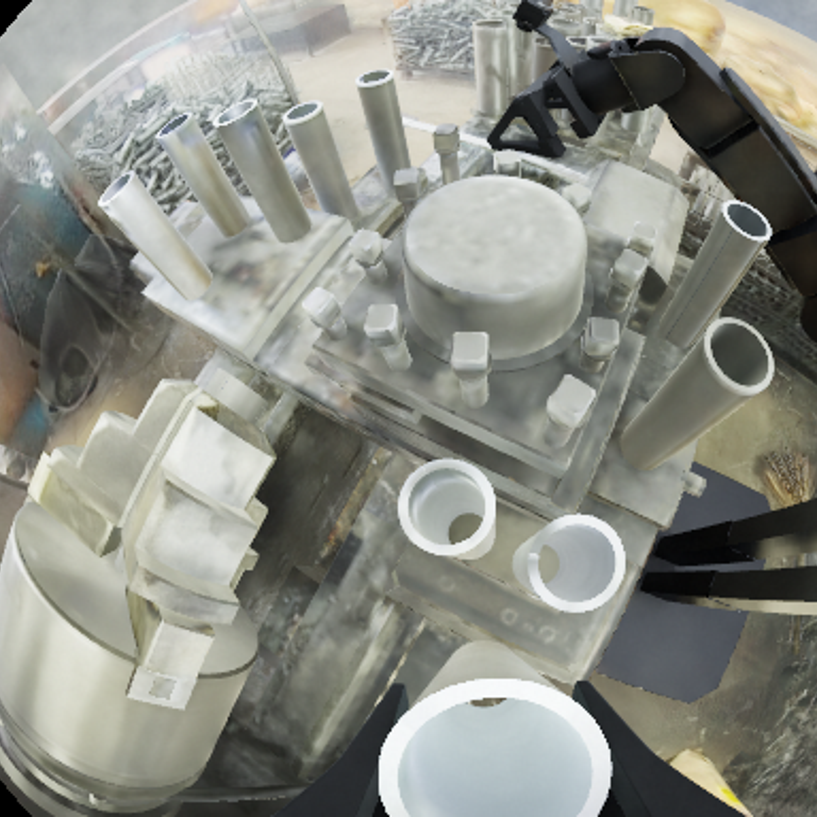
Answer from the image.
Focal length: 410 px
Distance from the claw tips to the steel tube at 728,345 is estimated at 22.1 centimeters.
Distance from the claw tips to the tube at 445,475 is estimated at 12.1 centimeters.
